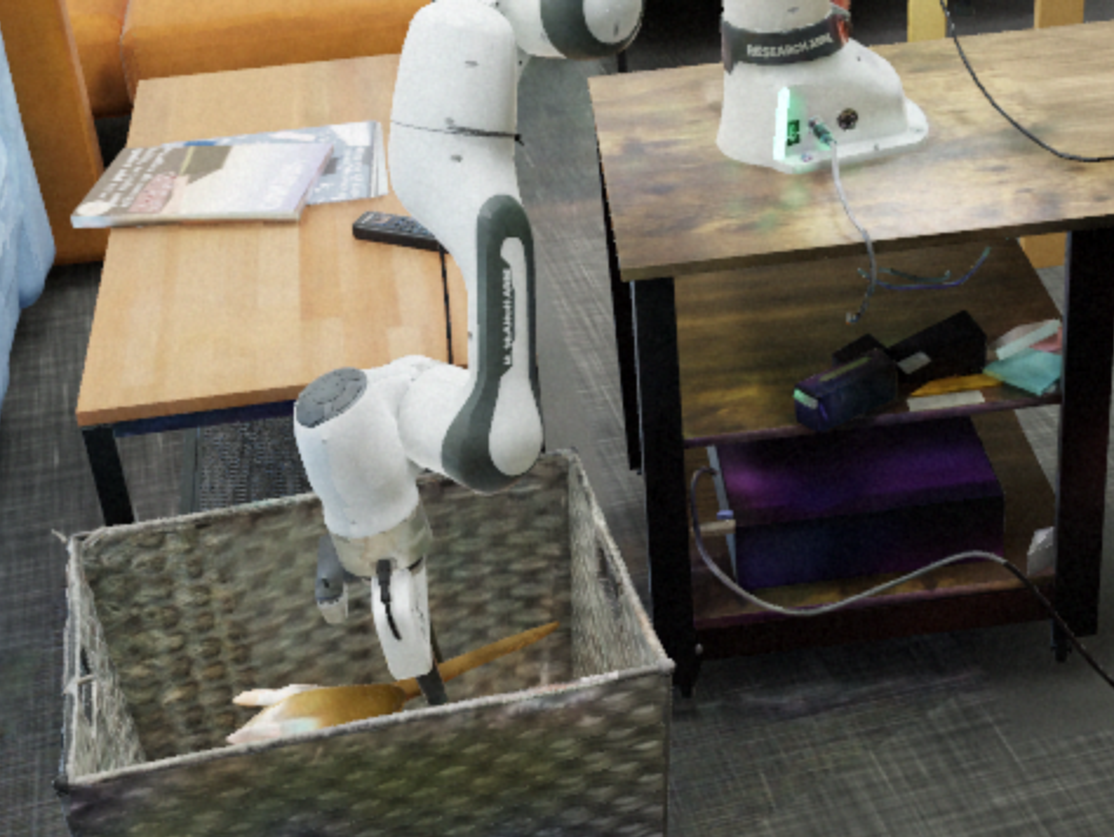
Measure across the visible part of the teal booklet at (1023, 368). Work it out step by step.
Real size ~ 7.2 cm
Opposite edges: (994, 361), (1059, 377)
Size in the image = sqrt((1059 - 994)**2 + (377 - 361)**2) = 67 px
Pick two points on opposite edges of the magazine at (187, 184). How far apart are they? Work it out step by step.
Real size ~ 26.9 cm
Opposite edges: (94, 187), (316, 181)
Size in the image = sqrt((316 - 94)**2 + (187 - 181)**2) = 222 px
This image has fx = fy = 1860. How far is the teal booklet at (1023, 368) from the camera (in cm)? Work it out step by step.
Depth = focal length * real size / size in the image = 1860 * 7.2 / 67 = 199.9 cm
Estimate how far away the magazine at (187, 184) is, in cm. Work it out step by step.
Depth = focal length * real size / size in the image = 1860 * 26.9 / 222 = 225.4 cm
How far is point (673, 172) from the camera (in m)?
1.943
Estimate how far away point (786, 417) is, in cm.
192.3
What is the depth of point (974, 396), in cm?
192.1
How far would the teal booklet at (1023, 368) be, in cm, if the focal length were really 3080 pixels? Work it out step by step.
Depth = focal length * real size / size in the image = 3080 * 7.2 / 67 = 331.0 cm
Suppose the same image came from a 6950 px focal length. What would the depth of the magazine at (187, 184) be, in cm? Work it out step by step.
Depth = focal length * real size / size in the image = 6950 * 26.9 / 222 = 842.1 cm
